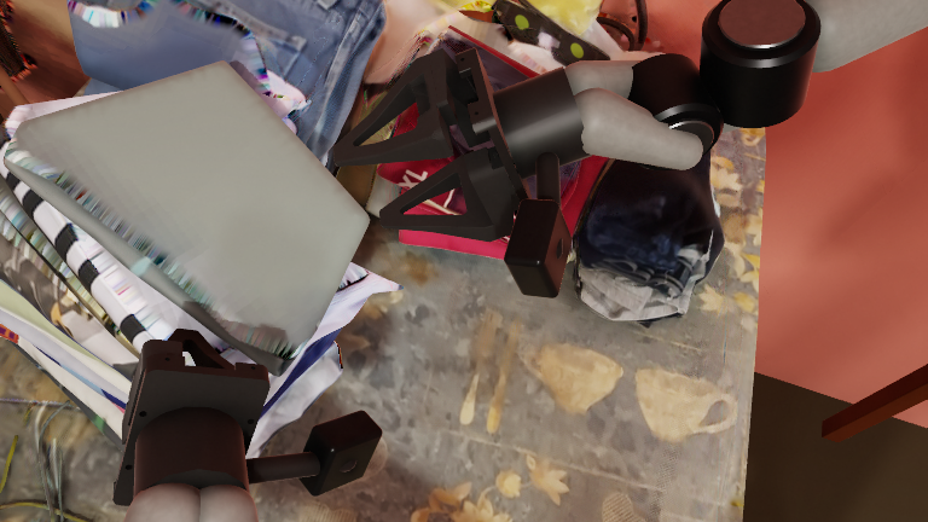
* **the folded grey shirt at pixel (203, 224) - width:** 153 mm.
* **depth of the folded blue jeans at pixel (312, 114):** 666 mm.
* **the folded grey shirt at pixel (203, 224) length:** 220 mm.
